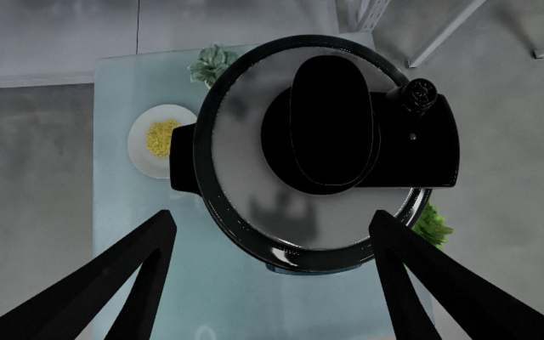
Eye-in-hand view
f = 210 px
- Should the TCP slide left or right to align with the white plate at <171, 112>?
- left
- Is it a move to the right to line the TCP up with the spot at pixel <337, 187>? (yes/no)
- yes
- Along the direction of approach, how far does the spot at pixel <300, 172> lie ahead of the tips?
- approx. 7.4 centimetres
